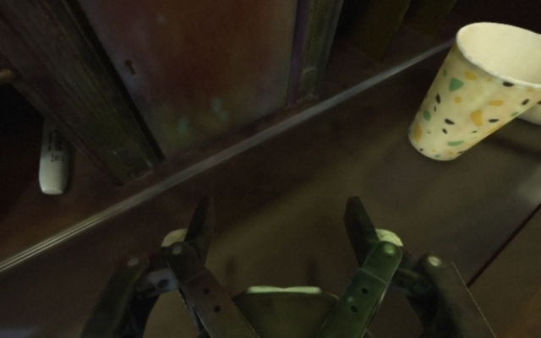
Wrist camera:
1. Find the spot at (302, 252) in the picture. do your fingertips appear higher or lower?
higher
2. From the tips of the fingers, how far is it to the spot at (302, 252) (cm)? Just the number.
7.2
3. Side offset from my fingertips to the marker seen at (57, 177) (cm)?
left: 19.9
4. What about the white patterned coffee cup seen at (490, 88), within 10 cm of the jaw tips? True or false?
false
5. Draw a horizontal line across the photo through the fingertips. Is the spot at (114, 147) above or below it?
above
